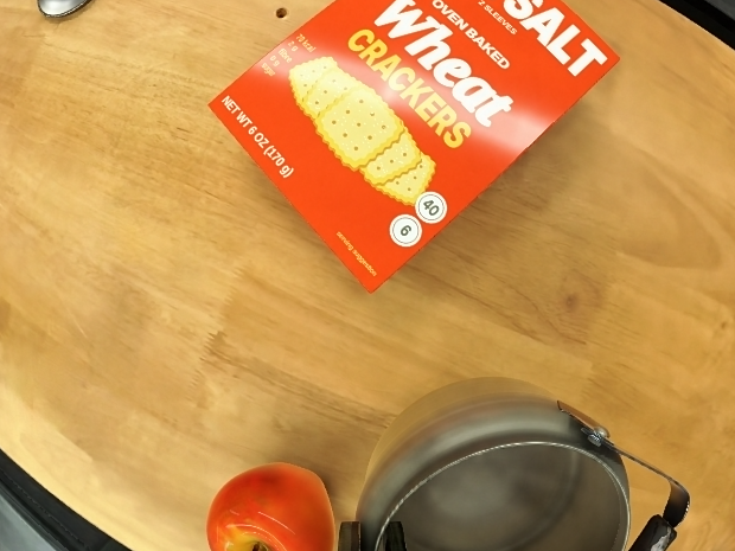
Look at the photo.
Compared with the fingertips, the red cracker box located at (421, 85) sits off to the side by 3 centimeters right.
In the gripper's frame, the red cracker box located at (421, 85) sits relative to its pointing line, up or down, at 20 centimeters up.
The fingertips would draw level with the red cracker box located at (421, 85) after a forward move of 6 centimeters.
